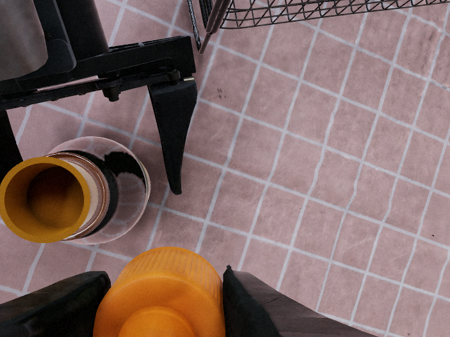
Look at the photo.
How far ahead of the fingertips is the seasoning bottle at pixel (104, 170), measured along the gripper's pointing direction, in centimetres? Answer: Approx. 3.7 cm.
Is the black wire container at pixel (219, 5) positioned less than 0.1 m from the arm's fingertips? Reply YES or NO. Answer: NO.
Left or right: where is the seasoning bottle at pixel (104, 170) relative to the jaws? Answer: Left.
